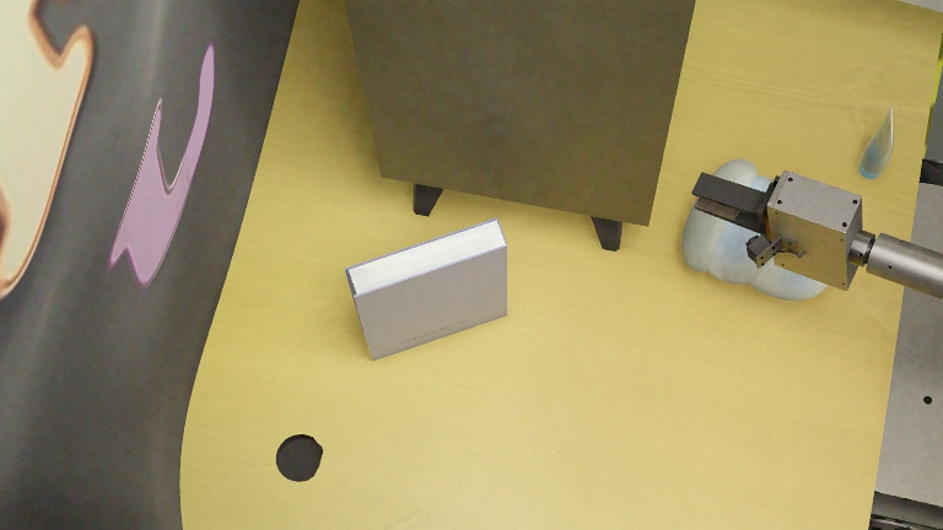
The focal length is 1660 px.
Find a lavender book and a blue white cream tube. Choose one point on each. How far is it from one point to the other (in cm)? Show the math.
Lavender book: pixel (475, 286), depth: about 183.9 cm
Blue white cream tube: pixel (882, 150), depth: about 194.2 cm
Offset across the image: about 50.2 cm
Depth offset = 194.2 - 183.9 = 10.3 cm
Distance = sqrt(offset across the image^2 + depth offset^2) = sqrt(50.2^2 + 10.3^2) = 51.2 cm
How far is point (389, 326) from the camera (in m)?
1.868
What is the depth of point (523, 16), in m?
1.475
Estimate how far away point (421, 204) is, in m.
2.007
